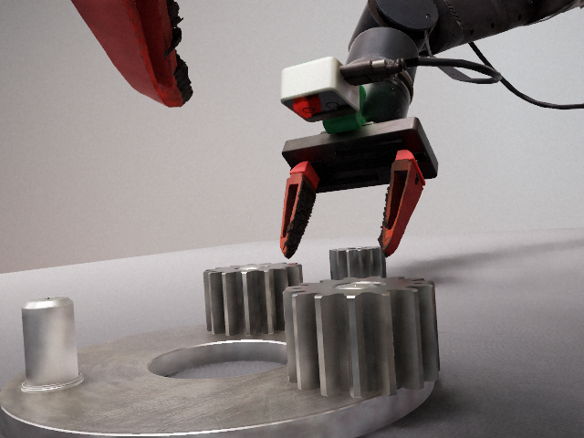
The distance between the lens and the spot at (315, 139) is 42.7 centimeters.
Between the spot at (527, 354) and the silver planetary gear at (399, 348), the one more in the foreground is the silver planetary gear at (399, 348).
The straight-line distance between the silver planetary gear at (399, 348) and the spot at (315, 139) is 29.3 centimeters.
The spot at (195, 351) lies at roughly 21.7 centimeters from the camera.
From the lens, the spot at (368, 326) is about 14.8 centimeters away.
In camera coordinates, the spot at (336, 324) has a depth of 14.9 centimeters.
